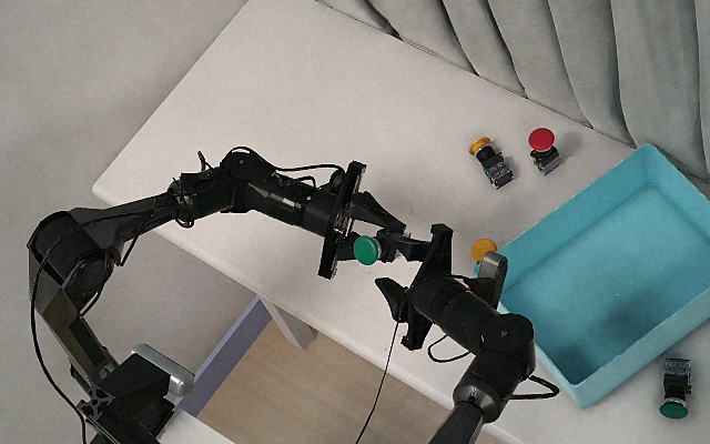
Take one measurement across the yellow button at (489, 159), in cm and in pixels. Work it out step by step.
True size ≈ 8.1 cm
Endpoints: (476, 140), (506, 183)
Size in the image = √((506 - 476)² + (183 - 140)²) = 52 px
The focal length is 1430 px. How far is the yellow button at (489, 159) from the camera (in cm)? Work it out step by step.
Depth = focal length · true size / size in the image = 1430 · 8.1 / 52 = 222.8 cm
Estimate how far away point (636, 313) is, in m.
1.994
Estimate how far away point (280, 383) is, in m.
2.920
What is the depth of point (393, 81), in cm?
229.8
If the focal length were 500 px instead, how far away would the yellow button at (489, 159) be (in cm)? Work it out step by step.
Depth = focal length · true size / size in the image = 500 · 8.1 / 52 = 77.9 cm
